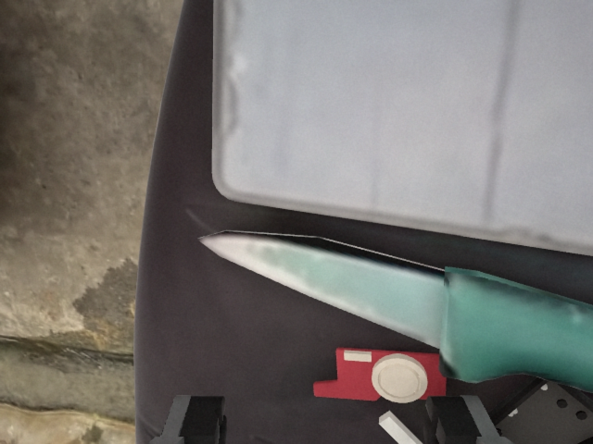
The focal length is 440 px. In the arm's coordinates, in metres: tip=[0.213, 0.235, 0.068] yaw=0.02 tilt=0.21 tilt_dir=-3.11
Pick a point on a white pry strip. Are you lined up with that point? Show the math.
White pry strip: pixel (389, 426)
Spot straight below the gripper: (333, 367)
Offset right in the picture ≈ 0.021 m
Offset up in the picture ≈ -0.017 m
Picture right, in the arm's axes = (cos(yaw), sin(yaw)) = (cos(0.02), sin(0.02)) = (1.000, 0.020)
Picture up, in the arm's axes = (-sin(yaw), cos(yaw)) = (-0.020, 1.000)
Move = offset right * picture right + offset up * picture up = 0.021 * (1.000, 0.020) + (-0.017) * (-0.020, 1.000) = (0.021, -0.017) m
Goal = tip + move = (0.213, 0.235) + (0.021, -0.017) = (0.234, 0.218) m
Length of the move = sqrt(0.021^2 + (-0.017)^2) = 0.027 m
Lined up (within 0.02 m)? 0.027 >= 0.02, so no
